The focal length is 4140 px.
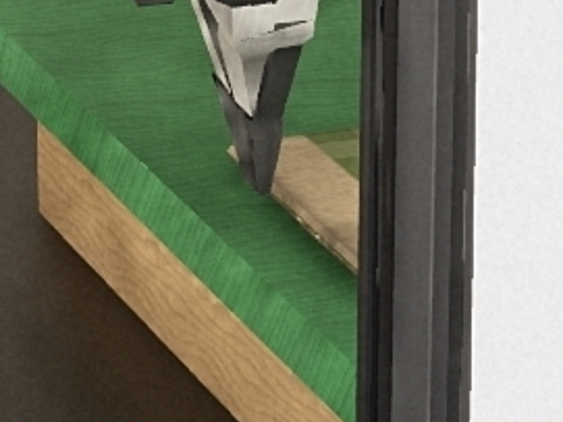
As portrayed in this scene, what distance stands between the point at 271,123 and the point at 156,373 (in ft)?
0.558

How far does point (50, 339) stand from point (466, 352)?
642mm

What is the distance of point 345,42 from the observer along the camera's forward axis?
136.7 centimetres

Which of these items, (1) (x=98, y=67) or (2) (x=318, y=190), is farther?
(1) (x=98, y=67)

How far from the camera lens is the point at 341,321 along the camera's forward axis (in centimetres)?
113.7

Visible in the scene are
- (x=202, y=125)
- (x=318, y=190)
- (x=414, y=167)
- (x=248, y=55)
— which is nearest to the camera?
(x=414, y=167)

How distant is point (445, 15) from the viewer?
677mm

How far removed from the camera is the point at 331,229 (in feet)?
3.864

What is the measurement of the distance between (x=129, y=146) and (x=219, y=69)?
0.116 meters

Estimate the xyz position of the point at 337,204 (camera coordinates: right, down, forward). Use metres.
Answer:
(0.016, -0.002, 1.197)

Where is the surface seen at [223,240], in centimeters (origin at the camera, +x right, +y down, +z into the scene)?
(-1.7, 0.8, 119.5)

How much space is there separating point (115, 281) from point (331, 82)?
0.101m

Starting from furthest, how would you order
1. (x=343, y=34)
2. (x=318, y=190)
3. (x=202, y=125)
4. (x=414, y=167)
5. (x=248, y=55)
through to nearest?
(x=343, y=34), (x=202, y=125), (x=318, y=190), (x=248, y=55), (x=414, y=167)

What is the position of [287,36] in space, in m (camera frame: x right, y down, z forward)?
(0.002, -0.047, 1.112)

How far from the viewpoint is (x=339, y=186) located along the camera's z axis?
1212mm

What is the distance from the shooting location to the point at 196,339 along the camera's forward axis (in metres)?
1.291

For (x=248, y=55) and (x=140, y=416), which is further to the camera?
(x=140, y=416)

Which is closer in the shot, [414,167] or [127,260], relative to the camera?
[414,167]

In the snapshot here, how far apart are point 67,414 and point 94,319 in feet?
0.258

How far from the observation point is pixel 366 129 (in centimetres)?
69.0

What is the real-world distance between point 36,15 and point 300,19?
0.298 metres

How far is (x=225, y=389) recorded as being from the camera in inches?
50.02

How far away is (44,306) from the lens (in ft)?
4.438
